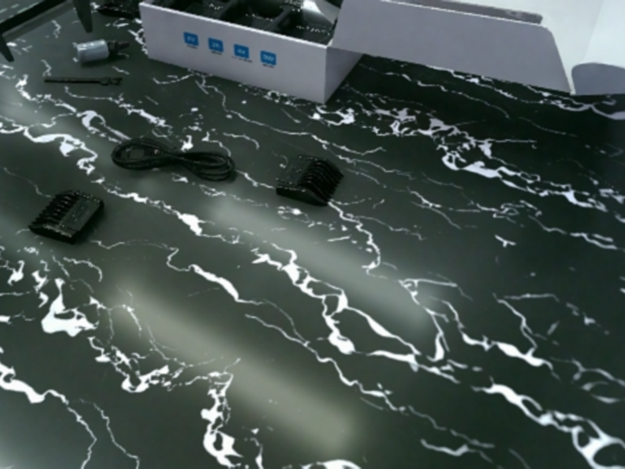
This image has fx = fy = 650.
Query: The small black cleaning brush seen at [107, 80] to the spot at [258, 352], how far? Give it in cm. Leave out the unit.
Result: 36.9
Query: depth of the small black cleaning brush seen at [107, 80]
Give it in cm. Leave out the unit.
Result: 66.2
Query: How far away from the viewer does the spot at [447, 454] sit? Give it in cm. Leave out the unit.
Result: 39.3
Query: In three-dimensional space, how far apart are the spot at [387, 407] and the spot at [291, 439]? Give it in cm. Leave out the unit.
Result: 6.4
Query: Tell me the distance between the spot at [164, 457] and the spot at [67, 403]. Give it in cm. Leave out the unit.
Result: 7.7
